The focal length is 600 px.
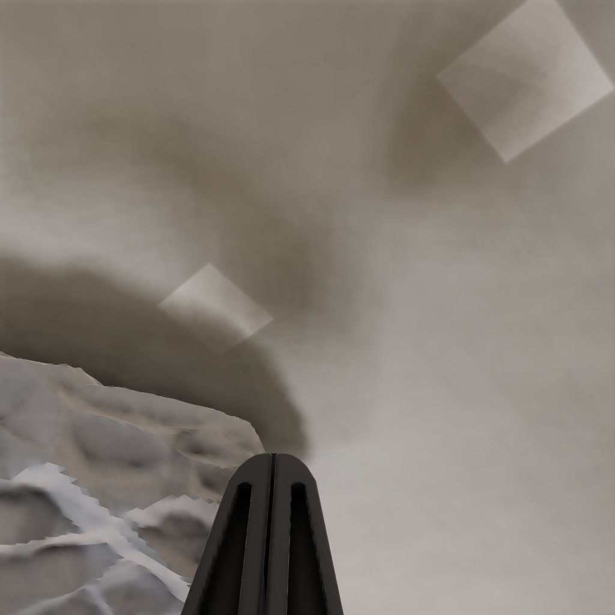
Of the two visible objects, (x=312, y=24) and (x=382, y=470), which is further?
(x=382, y=470)

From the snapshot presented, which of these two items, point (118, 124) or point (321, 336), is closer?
point (118, 124)

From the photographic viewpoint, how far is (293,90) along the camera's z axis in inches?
4.46

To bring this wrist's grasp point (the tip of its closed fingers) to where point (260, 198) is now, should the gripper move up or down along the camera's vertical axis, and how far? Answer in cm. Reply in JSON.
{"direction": "up", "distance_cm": 5.5}

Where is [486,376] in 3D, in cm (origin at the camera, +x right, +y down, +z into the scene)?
(4.5, 1.7, 15.2)

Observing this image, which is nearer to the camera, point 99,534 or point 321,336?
point 99,534

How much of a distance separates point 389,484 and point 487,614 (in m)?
0.087

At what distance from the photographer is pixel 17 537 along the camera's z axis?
0.119 meters

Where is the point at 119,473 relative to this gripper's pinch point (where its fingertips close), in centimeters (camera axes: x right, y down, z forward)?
(-3.4, 0.4, 1.4)

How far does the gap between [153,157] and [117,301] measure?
0.148 feet

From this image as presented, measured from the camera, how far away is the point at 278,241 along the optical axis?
13.6 centimetres

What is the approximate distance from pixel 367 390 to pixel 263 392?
3.0 centimetres

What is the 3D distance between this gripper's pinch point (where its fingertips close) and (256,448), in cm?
3.6

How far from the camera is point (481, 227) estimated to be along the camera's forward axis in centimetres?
12.5

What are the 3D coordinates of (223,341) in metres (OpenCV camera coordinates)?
(-0.022, 0.009, 0.159)

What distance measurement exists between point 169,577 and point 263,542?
43mm

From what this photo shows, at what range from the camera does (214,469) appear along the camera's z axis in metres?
0.137

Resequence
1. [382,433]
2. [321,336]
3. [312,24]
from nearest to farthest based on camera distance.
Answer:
[312,24], [321,336], [382,433]

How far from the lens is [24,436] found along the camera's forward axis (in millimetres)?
127

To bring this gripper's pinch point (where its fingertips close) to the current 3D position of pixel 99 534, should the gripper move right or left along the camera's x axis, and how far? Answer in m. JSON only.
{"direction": "left", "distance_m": 0.036}

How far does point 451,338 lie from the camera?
146mm

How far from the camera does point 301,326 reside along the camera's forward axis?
0.151 meters

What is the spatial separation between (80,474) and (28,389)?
2.6cm

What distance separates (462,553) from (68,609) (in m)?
0.135

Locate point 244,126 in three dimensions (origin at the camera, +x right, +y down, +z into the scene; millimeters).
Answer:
(-13, -36, 120)

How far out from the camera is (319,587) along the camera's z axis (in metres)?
0.090

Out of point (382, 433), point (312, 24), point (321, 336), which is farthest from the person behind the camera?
point (382, 433)
